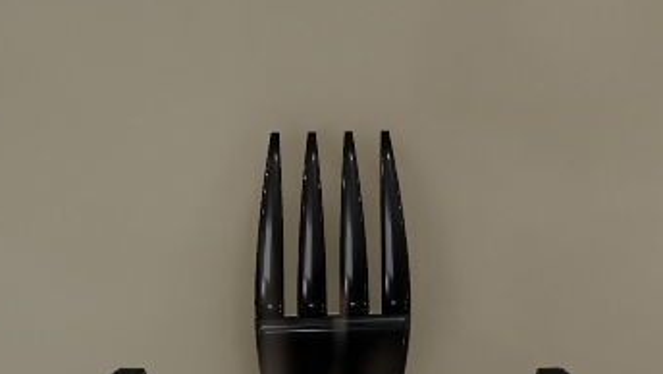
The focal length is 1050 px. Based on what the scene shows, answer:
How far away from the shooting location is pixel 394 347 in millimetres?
158

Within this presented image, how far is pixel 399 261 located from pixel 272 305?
0.020 m

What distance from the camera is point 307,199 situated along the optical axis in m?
0.152

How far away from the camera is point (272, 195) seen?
0.499ft

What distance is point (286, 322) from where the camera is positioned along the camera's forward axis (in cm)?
15.5

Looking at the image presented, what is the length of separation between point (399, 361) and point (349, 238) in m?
0.022

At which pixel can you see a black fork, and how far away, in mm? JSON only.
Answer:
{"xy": [355, 373], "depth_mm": 160}

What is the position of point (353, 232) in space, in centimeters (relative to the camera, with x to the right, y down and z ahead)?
(0.3, 0.7, 15.3)

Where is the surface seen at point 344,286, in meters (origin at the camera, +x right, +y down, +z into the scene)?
(0.002, 0.015, 0.154)

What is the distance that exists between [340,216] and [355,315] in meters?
0.015

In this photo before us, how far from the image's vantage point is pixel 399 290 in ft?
0.506

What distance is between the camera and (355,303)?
0.154 meters

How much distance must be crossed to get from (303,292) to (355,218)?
0.043 feet

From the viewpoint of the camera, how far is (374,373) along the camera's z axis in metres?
0.161

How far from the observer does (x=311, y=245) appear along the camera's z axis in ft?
0.501
